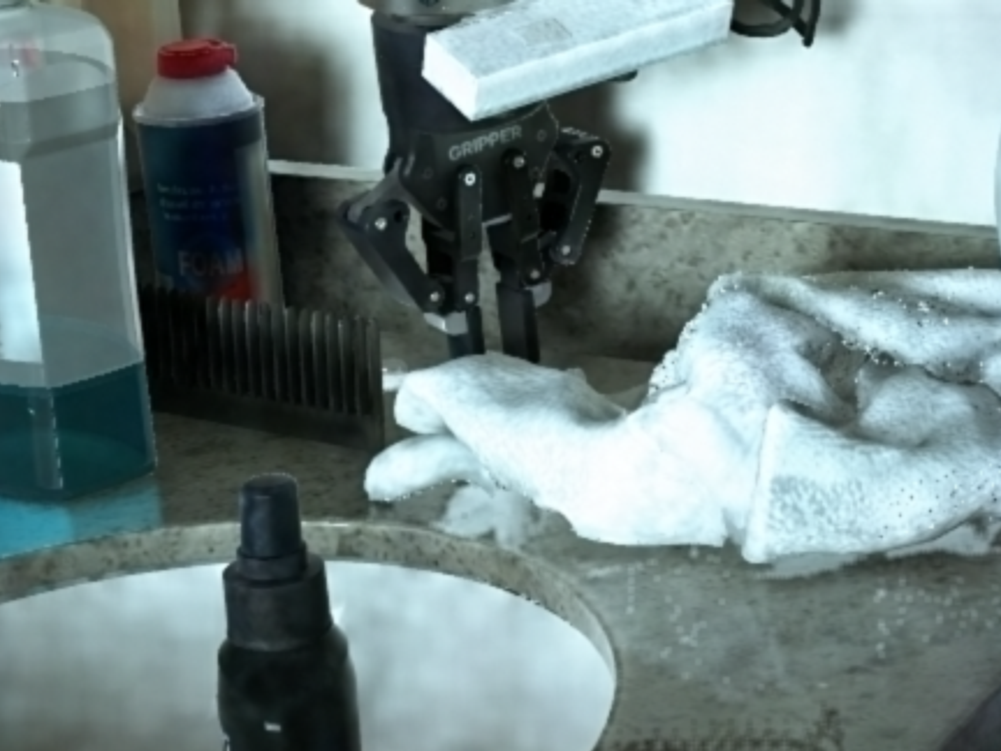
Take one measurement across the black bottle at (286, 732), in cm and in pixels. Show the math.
Actual size ≈ 3.6 cm
Opposite edges: (220, 736), (359, 728)
Size in pixels = sqrt((359 - 220)^2 + (736 - 728)^2) = 139 px
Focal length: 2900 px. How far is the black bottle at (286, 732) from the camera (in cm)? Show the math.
Distance from the camera = focal length * actual size / size in pixels = 2900 * 3.6 / 139 = 75.1 cm
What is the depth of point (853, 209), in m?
1.325
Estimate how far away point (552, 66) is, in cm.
118.3
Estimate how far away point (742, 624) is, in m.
1.082
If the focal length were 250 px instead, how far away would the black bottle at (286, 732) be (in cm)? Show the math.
Distance from the camera = focal length * actual size / size in pixels = 250 * 3.6 / 139 = 6.5 cm
